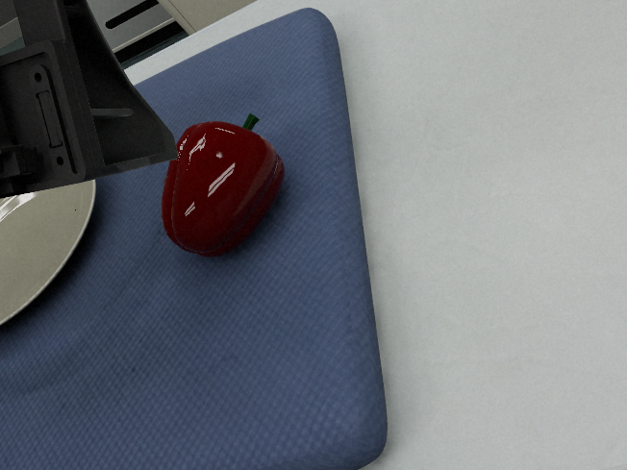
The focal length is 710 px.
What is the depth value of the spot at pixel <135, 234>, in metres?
0.561 m
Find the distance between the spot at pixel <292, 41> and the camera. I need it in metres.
0.615 m
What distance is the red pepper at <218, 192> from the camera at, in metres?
0.450 m
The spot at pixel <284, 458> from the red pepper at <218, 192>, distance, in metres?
0.167 m
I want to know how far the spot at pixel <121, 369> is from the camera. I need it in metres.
0.478 m
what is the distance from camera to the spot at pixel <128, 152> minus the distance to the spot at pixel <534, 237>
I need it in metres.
-0.143 m
